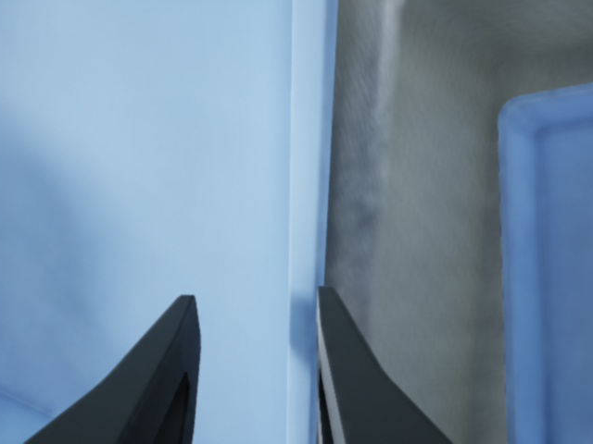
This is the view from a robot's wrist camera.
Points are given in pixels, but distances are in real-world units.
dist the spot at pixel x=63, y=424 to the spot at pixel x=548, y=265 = 16in
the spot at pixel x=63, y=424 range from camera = 3in
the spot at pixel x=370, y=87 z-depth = 13in
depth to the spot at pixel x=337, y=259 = 13in
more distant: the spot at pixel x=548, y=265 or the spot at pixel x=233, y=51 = the spot at pixel x=548, y=265
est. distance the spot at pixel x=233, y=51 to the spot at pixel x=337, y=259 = 7in
